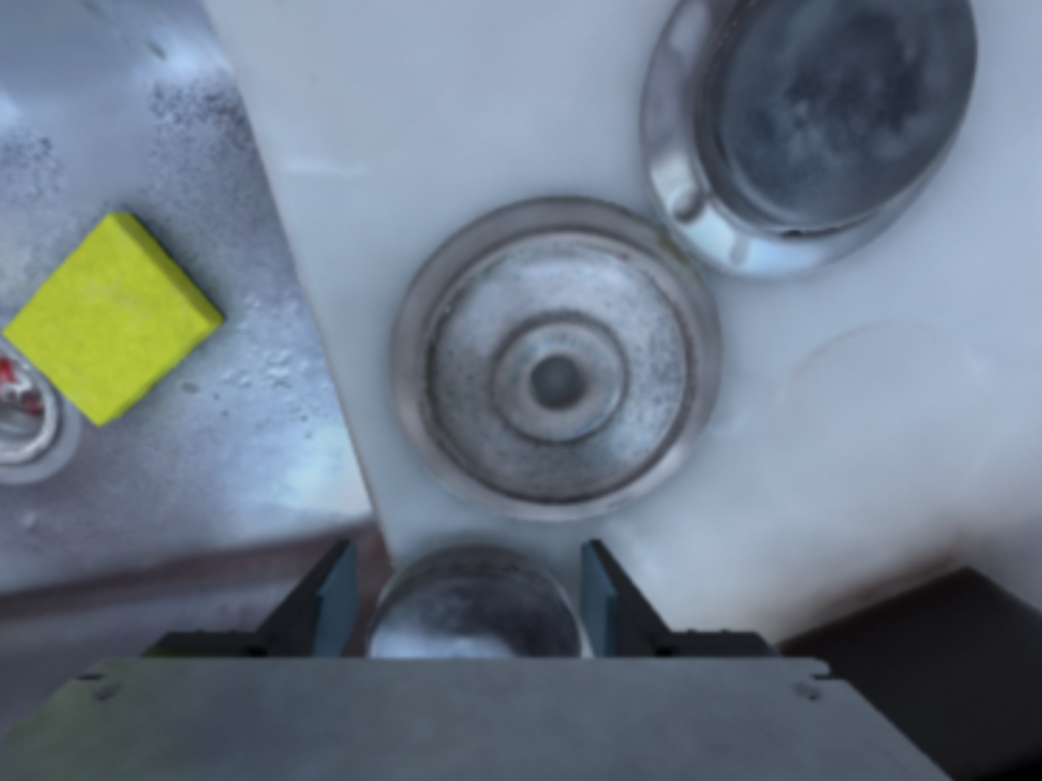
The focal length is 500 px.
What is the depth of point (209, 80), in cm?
25.1
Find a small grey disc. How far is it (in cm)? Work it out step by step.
Pixel: (832, 57)
Opposite edges: (694, 98), (968, 98)
Size in the image = 968 - 694 = 274 px
Real size ≈ 6.6 cm
Distance = focal length * real size / size in the image = 500 * 6.6 / 274 = 12.0 cm
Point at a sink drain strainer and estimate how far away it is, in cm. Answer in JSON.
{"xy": [4, 417], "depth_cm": 36.5}
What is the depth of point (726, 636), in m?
0.117
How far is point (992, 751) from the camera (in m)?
0.144
